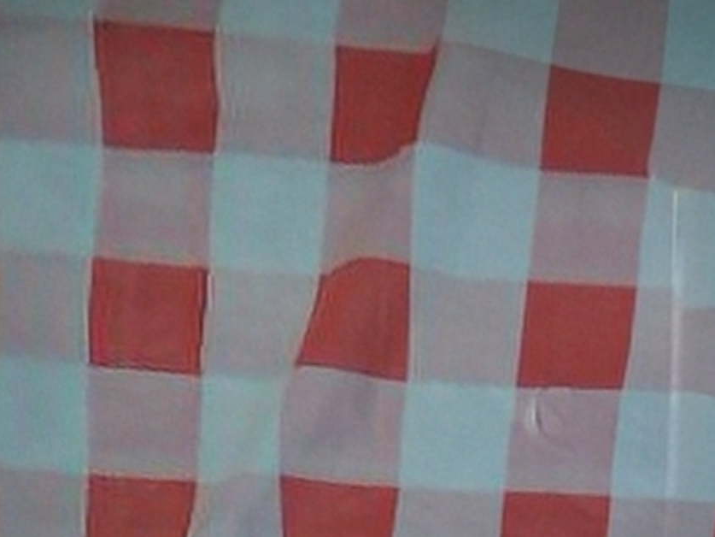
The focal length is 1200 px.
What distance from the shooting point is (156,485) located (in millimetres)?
454

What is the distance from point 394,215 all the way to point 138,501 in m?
0.145

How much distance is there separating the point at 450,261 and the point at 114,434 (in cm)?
14.1

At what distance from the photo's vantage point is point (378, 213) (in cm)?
43.8

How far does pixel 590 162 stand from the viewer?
434mm

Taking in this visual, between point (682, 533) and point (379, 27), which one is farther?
point (682, 533)

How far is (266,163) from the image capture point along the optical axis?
435mm

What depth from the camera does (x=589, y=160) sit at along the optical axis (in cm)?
43.4

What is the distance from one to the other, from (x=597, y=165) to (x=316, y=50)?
0.361ft

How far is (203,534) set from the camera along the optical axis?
457mm

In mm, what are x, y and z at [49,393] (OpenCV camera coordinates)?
(-114, 46, 449)

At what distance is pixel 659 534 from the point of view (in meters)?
0.456

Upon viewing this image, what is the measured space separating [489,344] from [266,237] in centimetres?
9.1

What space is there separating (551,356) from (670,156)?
0.281 ft

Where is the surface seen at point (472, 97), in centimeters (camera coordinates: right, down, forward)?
(4.2, -6.1, 43.1)

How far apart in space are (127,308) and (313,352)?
7.0 cm

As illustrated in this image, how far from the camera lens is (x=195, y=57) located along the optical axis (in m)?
0.430

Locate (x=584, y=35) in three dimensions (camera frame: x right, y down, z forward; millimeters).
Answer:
(82, -84, 428)

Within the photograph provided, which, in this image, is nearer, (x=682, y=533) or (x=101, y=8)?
(x=101, y=8)

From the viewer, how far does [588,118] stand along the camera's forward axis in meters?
0.432
